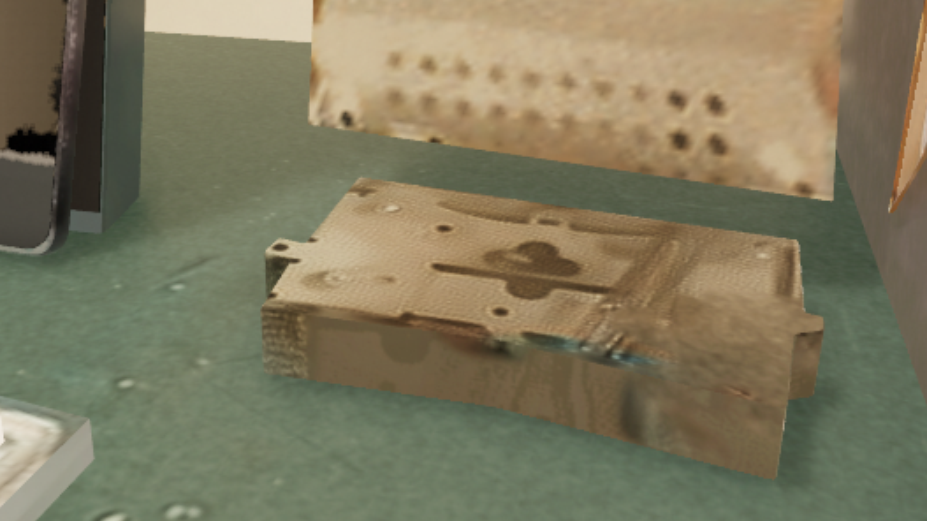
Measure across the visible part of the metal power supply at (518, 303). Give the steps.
Physical size ~ 14.3 cm
Edges: (265, 251), (817, 366)
Size in the image = sqrt((817 - 265)**2 + (366 - 251)**2) = 564 px
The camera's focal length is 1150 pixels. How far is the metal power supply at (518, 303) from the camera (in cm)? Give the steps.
Depth = focal length * physical size / size in the image = 1150 * 14.3 / 564 = 29.2 cm
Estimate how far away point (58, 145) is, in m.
0.344
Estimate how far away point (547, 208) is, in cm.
33.7
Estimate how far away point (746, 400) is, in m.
0.249
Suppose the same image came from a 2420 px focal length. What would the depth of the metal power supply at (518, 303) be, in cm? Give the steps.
Depth = focal length * physical size / size in the image = 2420 * 14.3 / 564 = 61.4 cm
